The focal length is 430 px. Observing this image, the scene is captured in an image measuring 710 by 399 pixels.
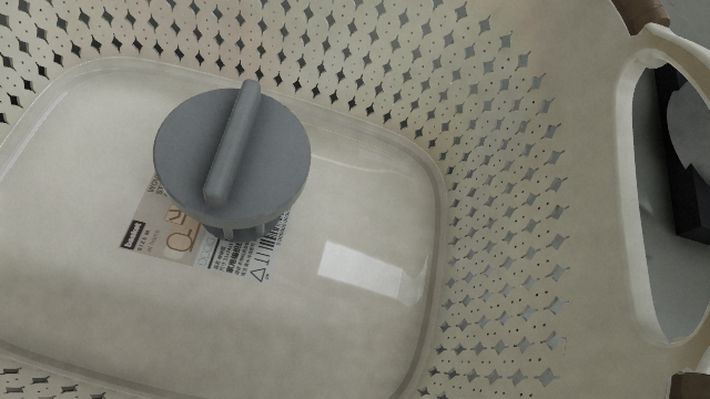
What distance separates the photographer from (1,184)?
0.730 feet

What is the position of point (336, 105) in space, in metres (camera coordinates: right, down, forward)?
(-0.012, -0.061, 0.275)

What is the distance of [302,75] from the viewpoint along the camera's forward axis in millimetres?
265

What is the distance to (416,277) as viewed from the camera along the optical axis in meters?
0.249

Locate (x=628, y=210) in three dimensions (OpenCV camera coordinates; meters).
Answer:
(0.088, 0.003, 0.137)

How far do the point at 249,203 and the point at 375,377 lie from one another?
11.5 cm

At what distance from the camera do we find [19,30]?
0.217 metres

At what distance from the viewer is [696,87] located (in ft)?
0.411

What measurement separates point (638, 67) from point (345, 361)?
0.182 m

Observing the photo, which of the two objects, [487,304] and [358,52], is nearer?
[487,304]

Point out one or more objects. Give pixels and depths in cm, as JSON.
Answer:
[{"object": "gray drain filter", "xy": [250, 141], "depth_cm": 18.6}]

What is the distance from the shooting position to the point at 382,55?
0.794ft

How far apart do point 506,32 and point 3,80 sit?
9.93 inches

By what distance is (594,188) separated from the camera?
152mm

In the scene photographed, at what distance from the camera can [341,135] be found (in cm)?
27.8

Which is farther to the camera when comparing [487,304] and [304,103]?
[304,103]

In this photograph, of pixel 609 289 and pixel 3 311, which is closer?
pixel 609 289

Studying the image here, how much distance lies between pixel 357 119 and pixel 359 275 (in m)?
0.103
